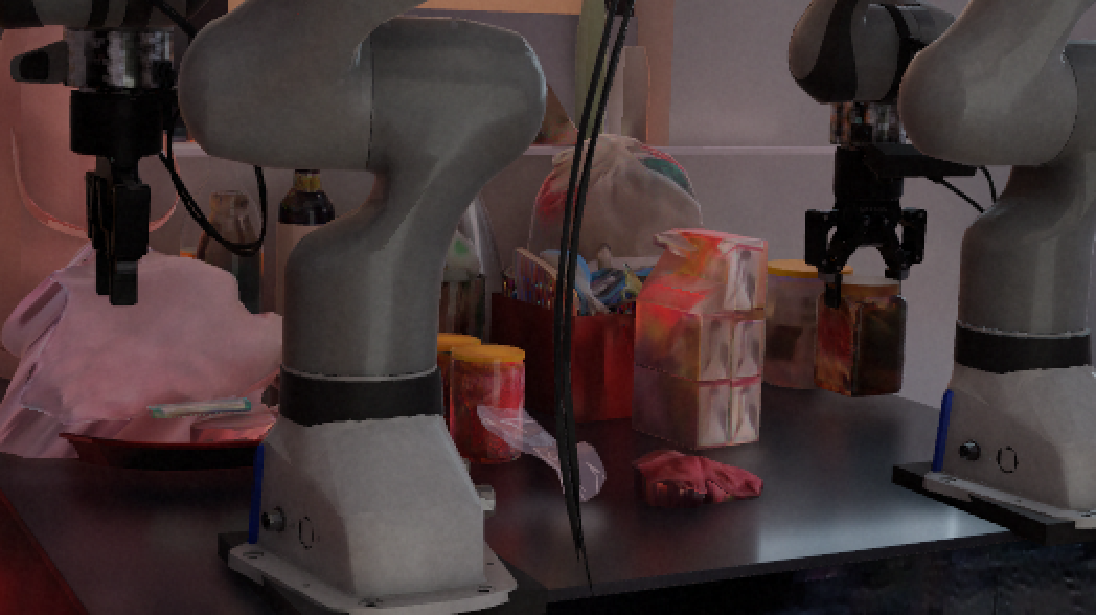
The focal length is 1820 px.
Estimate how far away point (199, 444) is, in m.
1.535
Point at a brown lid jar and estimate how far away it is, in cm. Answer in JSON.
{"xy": [856, 354], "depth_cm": 191.5}
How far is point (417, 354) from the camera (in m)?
1.270
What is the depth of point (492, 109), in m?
1.252
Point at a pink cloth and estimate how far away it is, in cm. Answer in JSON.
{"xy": [651, 484], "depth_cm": 150.2}
